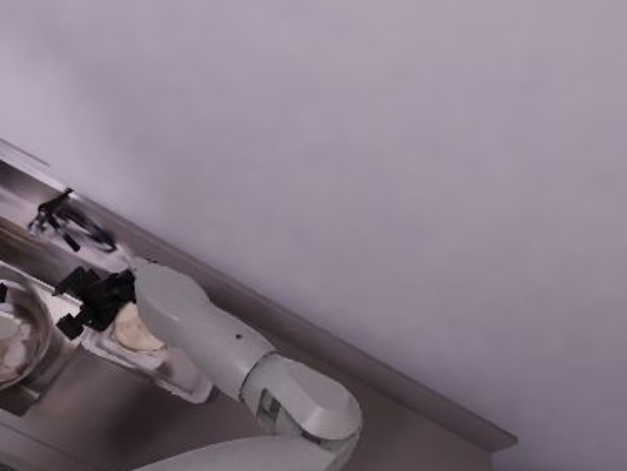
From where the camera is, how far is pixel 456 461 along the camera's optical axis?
4.551 ft

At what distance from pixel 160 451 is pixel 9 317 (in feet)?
1.97

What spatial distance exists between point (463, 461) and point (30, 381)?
1315 mm

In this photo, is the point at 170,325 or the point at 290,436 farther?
the point at 170,325

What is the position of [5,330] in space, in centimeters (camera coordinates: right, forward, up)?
(-84.8, 112.9, -26.4)

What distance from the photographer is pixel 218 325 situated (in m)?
0.68

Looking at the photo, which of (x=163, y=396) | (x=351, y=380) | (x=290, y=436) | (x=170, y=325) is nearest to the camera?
(x=290, y=436)

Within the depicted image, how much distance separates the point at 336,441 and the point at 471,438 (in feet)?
3.55

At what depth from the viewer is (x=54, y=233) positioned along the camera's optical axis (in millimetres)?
1178

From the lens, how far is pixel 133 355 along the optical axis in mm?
1079

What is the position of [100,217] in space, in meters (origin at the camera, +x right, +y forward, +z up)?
(-0.600, 1.172, 0.048)

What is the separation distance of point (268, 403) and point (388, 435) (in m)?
0.84

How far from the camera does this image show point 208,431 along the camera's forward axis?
41.77 inches

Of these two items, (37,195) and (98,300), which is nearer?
(98,300)

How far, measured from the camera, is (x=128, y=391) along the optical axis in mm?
1024

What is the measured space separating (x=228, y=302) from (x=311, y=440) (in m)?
0.76

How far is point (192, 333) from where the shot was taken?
2.228ft

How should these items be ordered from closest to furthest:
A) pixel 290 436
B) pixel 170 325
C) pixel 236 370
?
pixel 290 436 → pixel 236 370 → pixel 170 325

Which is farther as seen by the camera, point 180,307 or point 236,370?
point 180,307

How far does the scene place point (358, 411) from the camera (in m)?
0.61

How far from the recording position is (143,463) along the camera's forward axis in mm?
948

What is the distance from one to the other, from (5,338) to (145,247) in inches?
17.38

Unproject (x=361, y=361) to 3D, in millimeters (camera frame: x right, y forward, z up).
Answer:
(141, 1320, -390)
